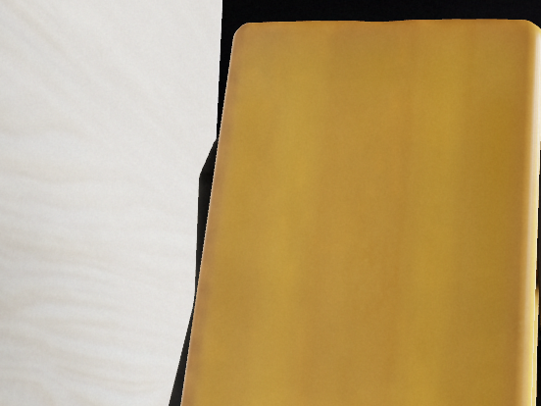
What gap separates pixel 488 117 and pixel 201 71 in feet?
1.456

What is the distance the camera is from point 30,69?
37.5 cm

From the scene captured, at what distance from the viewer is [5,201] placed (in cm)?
35.4

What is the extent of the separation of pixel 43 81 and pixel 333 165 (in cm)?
22.5

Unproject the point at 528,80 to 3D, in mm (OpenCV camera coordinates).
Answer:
(53, -25, 184)

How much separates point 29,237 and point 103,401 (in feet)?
0.351

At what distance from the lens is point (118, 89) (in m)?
0.467

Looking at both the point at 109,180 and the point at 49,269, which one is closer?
the point at 49,269

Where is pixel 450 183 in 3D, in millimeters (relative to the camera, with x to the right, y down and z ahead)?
(36, -4, 183)

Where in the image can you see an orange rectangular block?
(331,374)

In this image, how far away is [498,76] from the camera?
0.611ft

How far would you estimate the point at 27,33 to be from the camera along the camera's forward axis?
14.67 inches

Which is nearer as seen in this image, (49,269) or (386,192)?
(386,192)

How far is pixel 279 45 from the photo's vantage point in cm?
20.3

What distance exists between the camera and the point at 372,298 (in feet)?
0.596

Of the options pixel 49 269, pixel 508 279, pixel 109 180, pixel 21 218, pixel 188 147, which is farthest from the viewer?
pixel 188 147

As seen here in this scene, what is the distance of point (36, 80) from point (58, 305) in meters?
0.094

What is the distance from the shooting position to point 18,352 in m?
0.363
